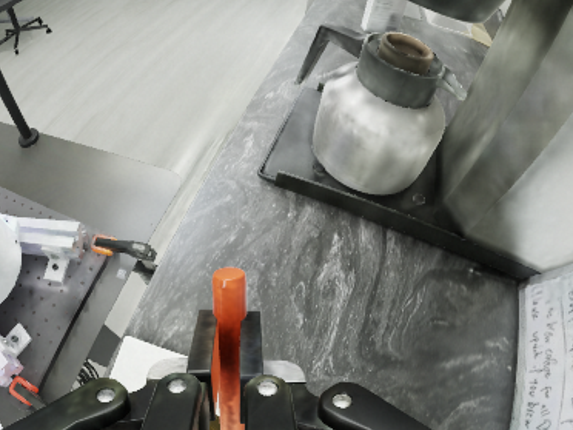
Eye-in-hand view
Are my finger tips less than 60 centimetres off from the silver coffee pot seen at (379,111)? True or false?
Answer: true
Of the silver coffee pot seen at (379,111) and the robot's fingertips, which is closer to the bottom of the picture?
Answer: the robot's fingertips
